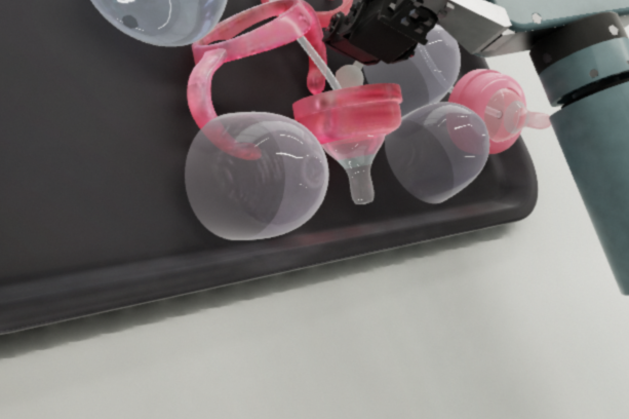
Measure the width of the clear dome cap located at (236, 175) from the image. (Unit: centimetres)
6.3 centimetres
What's the camera's distance to the pink handle located at (275, 35) in centimetres?
29.1 centimetres
If you stretched a string from the pink collar located at (350, 126) straight to the clear dome cap located at (236, 175), how long would it be in centimetres?
7.7 centimetres
